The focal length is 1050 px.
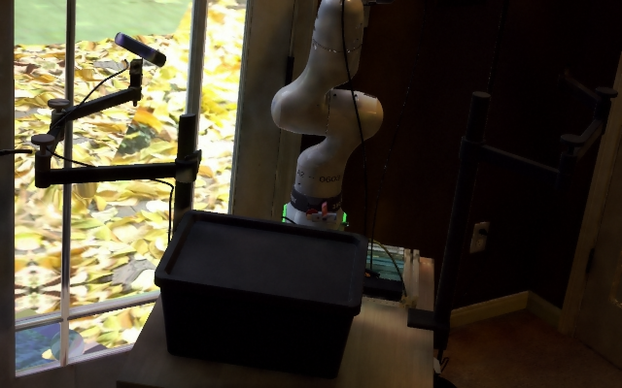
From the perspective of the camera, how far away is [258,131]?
296.8 centimetres

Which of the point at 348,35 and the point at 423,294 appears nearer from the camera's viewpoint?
the point at 348,35

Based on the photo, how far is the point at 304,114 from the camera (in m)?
2.367

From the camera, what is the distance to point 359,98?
7.840 feet

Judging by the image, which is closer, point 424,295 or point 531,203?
point 424,295

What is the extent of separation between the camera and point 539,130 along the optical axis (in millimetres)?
3632

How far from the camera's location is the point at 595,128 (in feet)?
7.339

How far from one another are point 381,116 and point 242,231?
419mm

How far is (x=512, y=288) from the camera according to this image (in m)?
3.905

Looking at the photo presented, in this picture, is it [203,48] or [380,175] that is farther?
[380,175]

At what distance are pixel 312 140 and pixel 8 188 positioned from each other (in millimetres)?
905

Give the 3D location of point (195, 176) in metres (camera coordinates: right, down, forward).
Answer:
(-0.249, -0.039, 2.273)

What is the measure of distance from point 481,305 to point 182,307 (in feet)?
6.475

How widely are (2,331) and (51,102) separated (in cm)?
80.6

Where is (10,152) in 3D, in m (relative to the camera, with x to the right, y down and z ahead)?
(-0.719, -0.099, 2.514)

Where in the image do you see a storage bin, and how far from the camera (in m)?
(220, 336), 2.090 m

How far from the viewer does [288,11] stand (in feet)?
9.382

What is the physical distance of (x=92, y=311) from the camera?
114.47 inches

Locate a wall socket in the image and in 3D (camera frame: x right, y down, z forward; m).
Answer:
[477,240], at (0.582, 0.161, 3.676)
